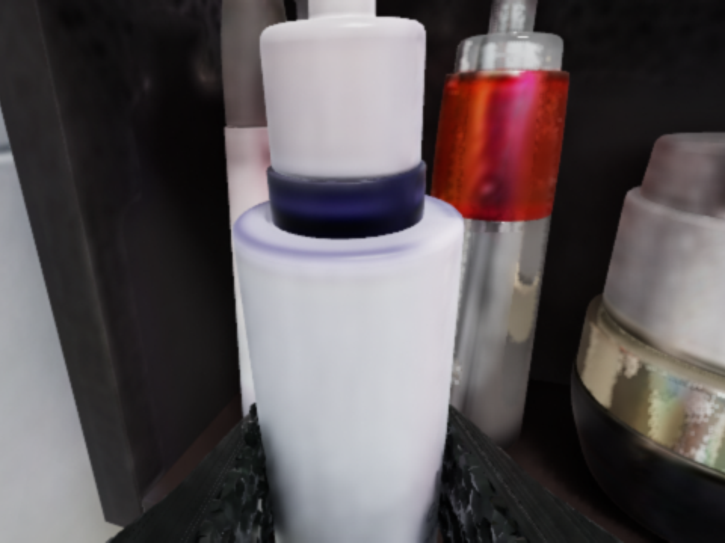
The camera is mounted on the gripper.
Who's farther from the camera here, the white bottle @ (x=393, y=266) or the cream jar @ (x=680, y=305)?
the cream jar

Please report the distance between the lens and point (x=527, y=101).
11.5 centimetres

depth of point (x=523, y=258)
13.0 centimetres

Depth of point (x=722, y=471) from the viewer?
10.4 centimetres

depth from camera for point (x=503, y=424)
14.9 centimetres

How far away from the viewer does point (x=55, y=233) sit?
10.5 centimetres

Work out how far point (x=674, y=73) is from the camera's viewpoint.
14.9 centimetres

how far the white bottle @ (x=393, y=266) from point (x=527, y=101)
8.1 centimetres

